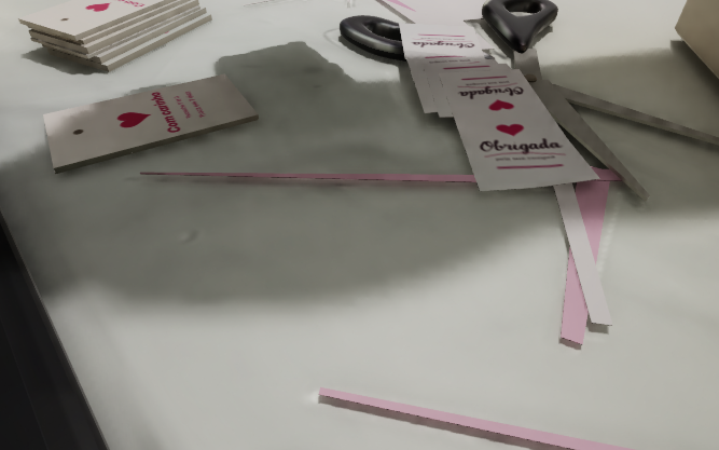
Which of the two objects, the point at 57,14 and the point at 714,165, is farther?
the point at 57,14

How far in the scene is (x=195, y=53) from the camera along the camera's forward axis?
0.906ft

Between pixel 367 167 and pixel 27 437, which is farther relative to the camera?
pixel 367 167

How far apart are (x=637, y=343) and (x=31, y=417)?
6.24 inches

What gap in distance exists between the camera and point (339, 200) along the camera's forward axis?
0.18 meters

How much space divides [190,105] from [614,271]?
0.19 m

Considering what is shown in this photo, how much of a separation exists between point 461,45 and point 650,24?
155mm

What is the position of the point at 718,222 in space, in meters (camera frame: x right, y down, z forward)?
(0.132, -0.001, 0.178)

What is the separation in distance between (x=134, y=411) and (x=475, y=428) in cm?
8.7

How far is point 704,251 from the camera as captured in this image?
0.17 metres

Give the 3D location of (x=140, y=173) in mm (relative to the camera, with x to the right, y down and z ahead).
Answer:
(-88, -21, 187)

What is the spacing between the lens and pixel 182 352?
0.13 meters

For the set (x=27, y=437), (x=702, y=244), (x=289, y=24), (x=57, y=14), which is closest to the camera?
(x=27, y=437)

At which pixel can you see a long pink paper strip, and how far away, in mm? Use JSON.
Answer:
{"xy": [386, 176], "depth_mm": 189}

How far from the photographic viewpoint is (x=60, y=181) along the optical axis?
0.19 meters

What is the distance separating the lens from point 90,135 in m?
0.20

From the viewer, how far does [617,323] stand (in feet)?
0.47

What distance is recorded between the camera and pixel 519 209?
180 mm

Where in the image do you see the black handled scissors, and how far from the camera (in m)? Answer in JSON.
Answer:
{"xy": [545, 12], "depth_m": 0.300}
